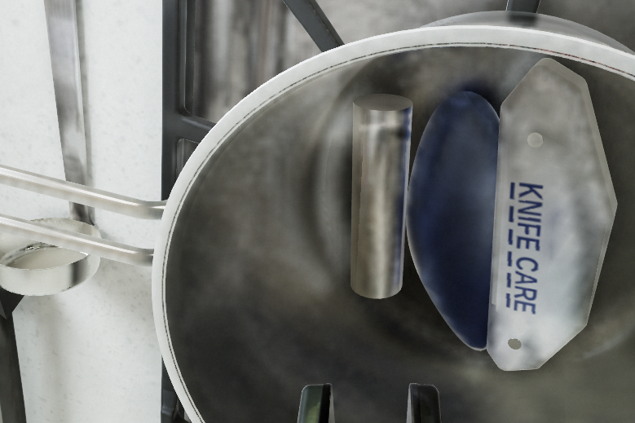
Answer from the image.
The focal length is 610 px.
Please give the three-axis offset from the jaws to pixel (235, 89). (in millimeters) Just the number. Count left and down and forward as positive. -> [70, -16, 192]
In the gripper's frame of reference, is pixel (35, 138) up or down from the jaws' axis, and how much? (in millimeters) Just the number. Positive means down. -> 23
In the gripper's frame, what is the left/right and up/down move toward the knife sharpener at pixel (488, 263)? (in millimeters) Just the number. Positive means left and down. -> [-44, 22]
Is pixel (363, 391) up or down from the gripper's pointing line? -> down
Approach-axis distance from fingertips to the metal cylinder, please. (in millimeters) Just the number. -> 101
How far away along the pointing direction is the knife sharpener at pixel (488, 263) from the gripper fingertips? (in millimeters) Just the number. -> 94
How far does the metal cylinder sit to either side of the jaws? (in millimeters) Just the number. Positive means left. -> -4
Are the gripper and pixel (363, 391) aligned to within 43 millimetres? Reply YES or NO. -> NO.
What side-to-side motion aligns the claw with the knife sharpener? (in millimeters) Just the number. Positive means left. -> -44
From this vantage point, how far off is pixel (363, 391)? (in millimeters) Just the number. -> 238
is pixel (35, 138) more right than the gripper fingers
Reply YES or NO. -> NO.
